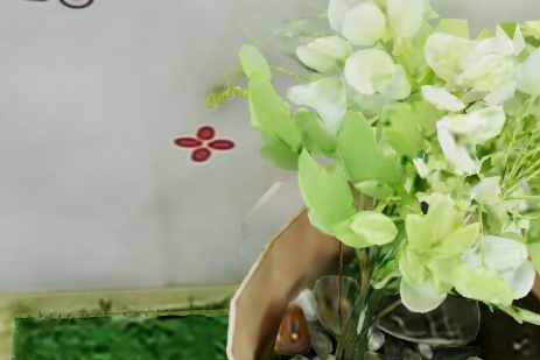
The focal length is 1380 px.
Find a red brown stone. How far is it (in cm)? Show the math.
Position in the image: (300, 338)
Edge pixels: (290, 355), (302, 308)
Span in the image = √((302 − 290)² + (355 − 308)²) = 49 px
True span ≈ 2.7 cm
Distance = focal length × true span / span in the image = 1380 × 2.7 / 49 = 76.0 cm
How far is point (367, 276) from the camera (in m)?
0.686
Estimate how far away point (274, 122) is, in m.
0.640
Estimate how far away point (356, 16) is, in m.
0.637
